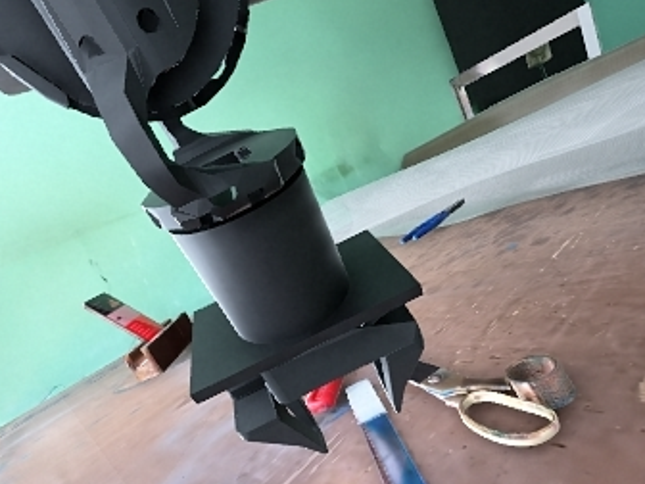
**Estimate the distance that separates the brown phone stand seen at (141, 363) and the scissors seen at (549, 392). Report lengths in m. Just the number.**
0.726

**Where along the depth axis is the brown phone stand seen at (141, 363), counting from the camera in m? Just the number.**
0.750

**Range to the scissors seen at (549, 392) in m? Just the number.**
0.242

**Which of these is closer to the viewer: the spot at pixel (615, 237) or the spot at pixel (381, 296)?**
spot at pixel (381, 296)

**Range to the spot at pixel (538, 266) in m? Just the number.**
0.462

**Check whether the distance from the camera to the spot at pixel (196, 433) is below 0.3 m.**
no

